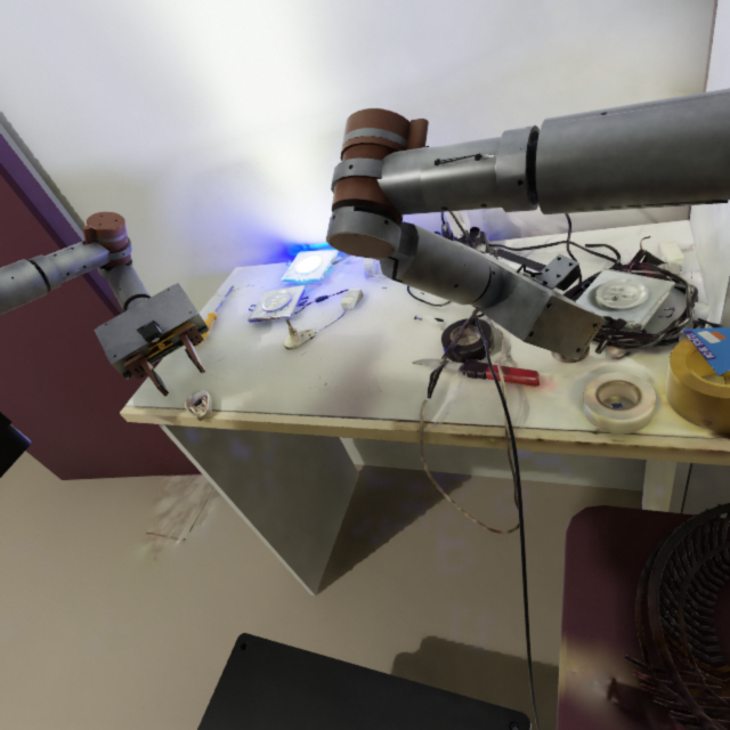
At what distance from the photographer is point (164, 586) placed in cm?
141.6

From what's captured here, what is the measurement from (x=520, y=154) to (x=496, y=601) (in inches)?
42.03

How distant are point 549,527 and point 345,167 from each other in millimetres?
1096

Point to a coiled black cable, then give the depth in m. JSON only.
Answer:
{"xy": [608, 339], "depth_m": 0.560}

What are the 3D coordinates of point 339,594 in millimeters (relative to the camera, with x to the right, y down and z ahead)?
(-64, 573, 1242)

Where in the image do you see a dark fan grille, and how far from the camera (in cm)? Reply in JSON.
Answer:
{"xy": [667, 546], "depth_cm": 59.8}

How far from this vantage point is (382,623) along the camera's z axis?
1161 millimetres

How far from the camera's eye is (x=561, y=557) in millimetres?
1145

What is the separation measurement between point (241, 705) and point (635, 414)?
27.74 inches

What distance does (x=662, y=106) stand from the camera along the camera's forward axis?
26.9 cm

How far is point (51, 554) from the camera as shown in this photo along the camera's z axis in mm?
1638

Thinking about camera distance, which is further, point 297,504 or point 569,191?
point 297,504

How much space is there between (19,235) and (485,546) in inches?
50.44

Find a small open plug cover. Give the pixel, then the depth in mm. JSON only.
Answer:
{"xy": [204, 408], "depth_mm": 724}

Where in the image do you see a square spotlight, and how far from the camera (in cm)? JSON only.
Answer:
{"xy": [614, 295], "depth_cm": 60.3}

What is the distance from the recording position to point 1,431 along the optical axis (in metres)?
0.160

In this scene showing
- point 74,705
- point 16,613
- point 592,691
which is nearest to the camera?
point 592,691

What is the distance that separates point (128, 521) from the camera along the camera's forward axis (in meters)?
1.641

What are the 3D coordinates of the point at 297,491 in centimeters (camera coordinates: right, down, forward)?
(-16.1, 29.9, 118.3)

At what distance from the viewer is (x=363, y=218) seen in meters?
0.357

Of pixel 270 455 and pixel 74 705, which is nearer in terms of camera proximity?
pixel 270 455

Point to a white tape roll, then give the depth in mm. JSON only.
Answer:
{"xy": [627, 384], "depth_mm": 507}
